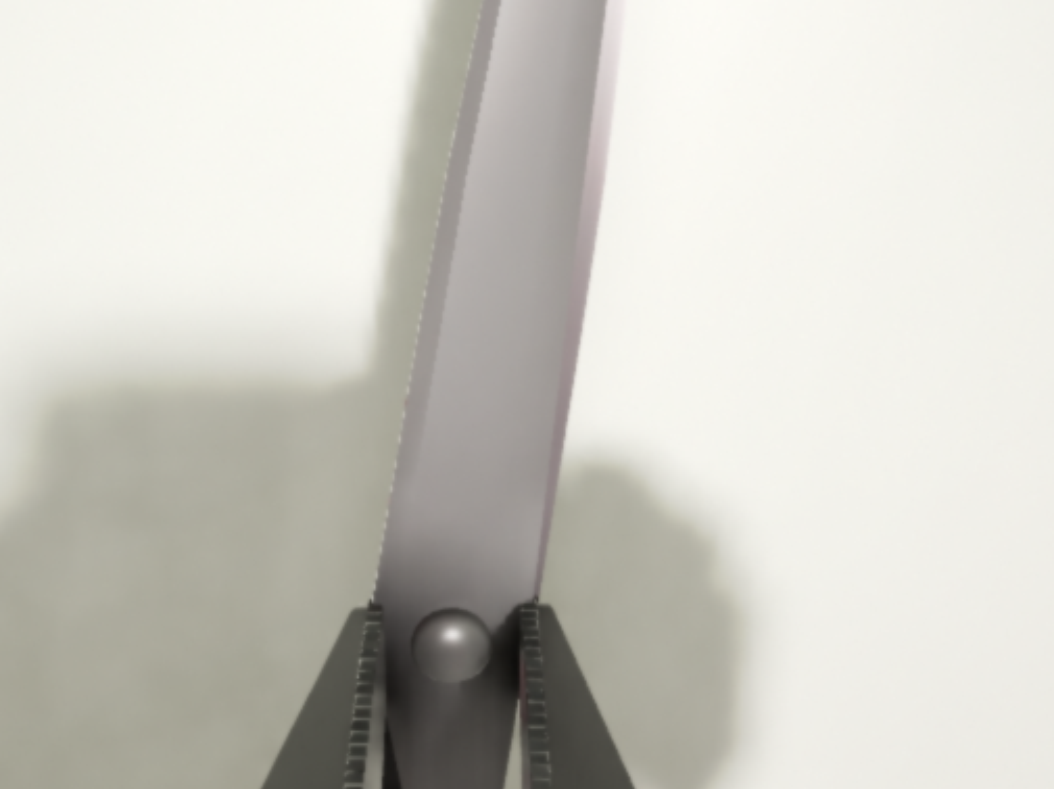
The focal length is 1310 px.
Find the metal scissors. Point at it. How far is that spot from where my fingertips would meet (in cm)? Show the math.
Where the fingertips would meet: at (453, 607), depth ≈ 9.8 cm
Metal scissors: at (506, 130), depth ≈ 8.1 cm
Ahead = object depth - fingertip depth = 8.1 - 9.8 = -1.7 cm
Right of the fingertips ≈ 0.4 cm
Down from the fingertips ≈ -3.3 cm
Straight-line distance = √(ahead² + right² + down²) = √((-1.7)² + 0.4² + (-3.3)²) = 3.7 cm
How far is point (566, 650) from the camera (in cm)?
8.8
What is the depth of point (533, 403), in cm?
8.8
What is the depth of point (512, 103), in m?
0.08
